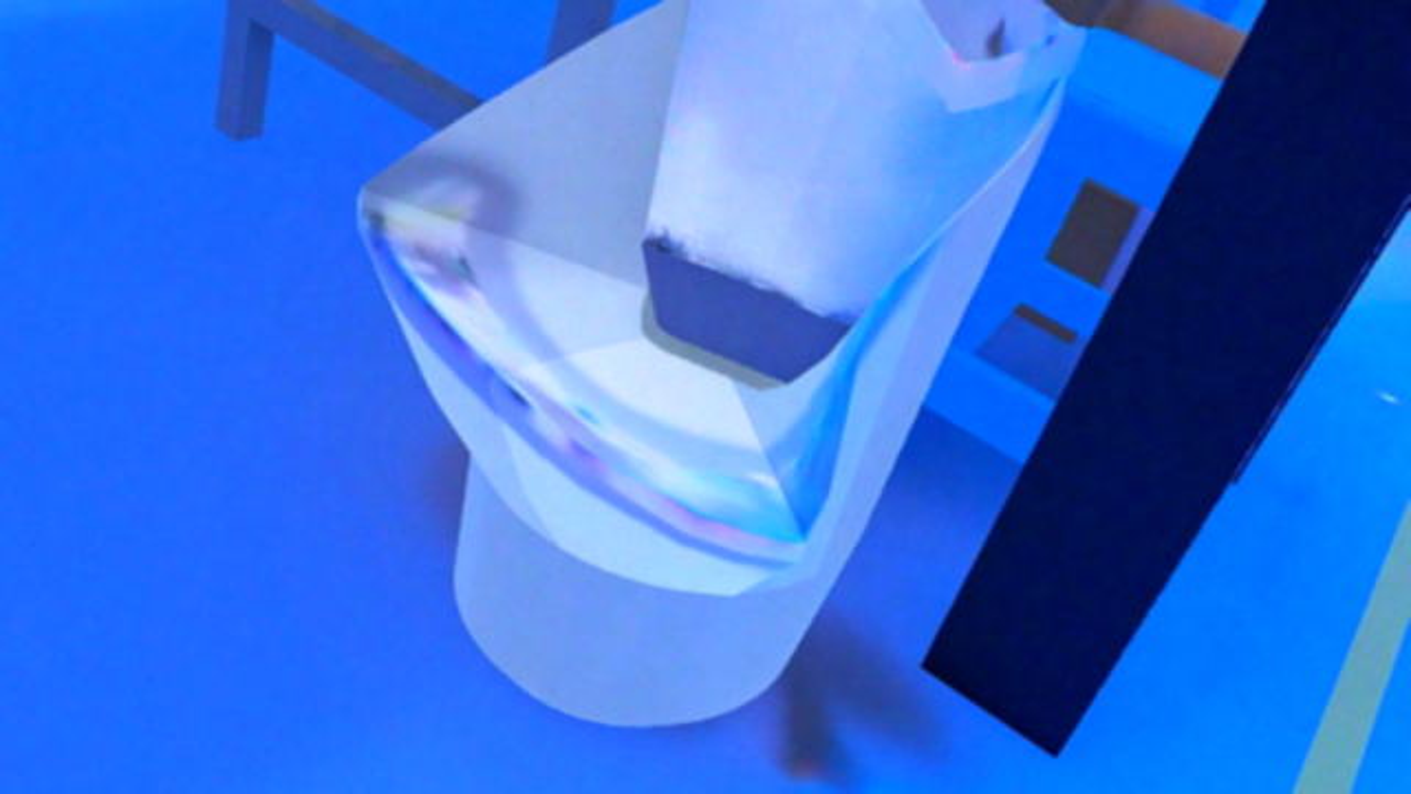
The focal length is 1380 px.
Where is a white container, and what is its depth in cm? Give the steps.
Pixel: (887, 120)
Opposite edges: (392, 164), (919, 412)
Span in pixels = √((919 − 392)² + (412 − 164)²) = 582 px
True span ≈ 38.8 cm
Depth = focal length × true span ÷ span in pixels = 1380 × 38.8 ÷ 582 = 92.0 cm
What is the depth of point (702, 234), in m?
0.923
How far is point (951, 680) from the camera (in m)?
1.227
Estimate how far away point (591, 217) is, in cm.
97.7
